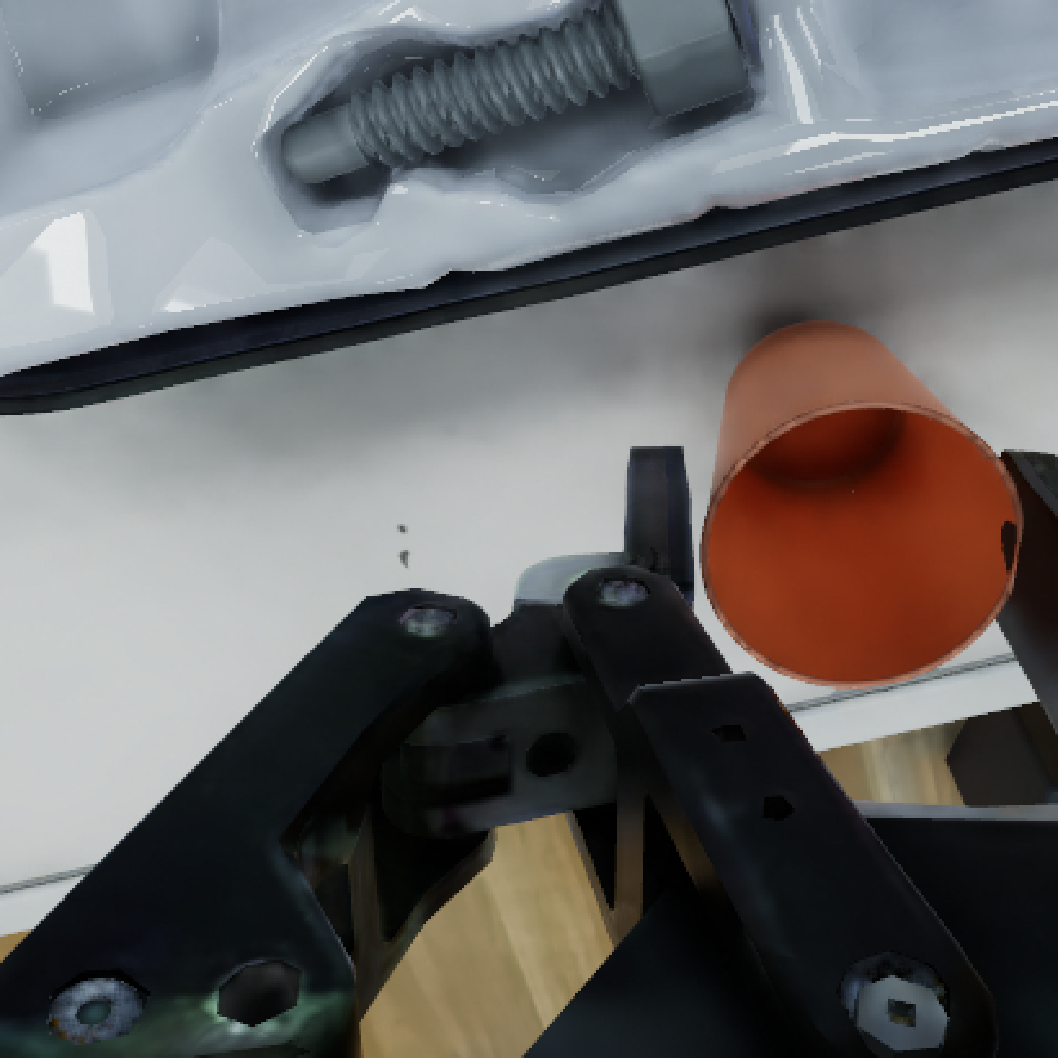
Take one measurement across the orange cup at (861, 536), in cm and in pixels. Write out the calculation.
Real size: about 4.9 cm
Edges: (836, 688), (892, 351)
Size in the image = sqrt((892 - 836)^2 + (688 - 351)^2) = 342 px
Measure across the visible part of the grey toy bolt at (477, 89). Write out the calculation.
Real size: about 5.2 cm
Edges: (284, 154), (729, 5)
Size in the image = sqrt((729 - 284)^2 + (154 - 5)^2) = 469 px
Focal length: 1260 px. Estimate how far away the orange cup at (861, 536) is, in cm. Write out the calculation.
Distance = focal length * real size / size in the image = 1260 * 4.9 / 342 = 18.1 cm
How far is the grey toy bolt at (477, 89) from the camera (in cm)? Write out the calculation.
Distance = focal length * real size / size in the image = 1260 * 5.2 / 469 = 14.0 cm
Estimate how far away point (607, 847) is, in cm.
12.4
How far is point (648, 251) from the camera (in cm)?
16.0
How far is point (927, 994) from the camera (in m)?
0.07
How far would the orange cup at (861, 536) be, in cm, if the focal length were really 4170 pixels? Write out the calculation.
Distance = focal length * real size / size in the image = 4170 * 4.9 / 342 = 59.7 cm
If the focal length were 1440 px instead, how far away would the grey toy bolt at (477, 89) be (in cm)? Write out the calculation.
Distance = focal length * real size / size in the image = 1440 * 5.2 / 469 = 16.0 cm
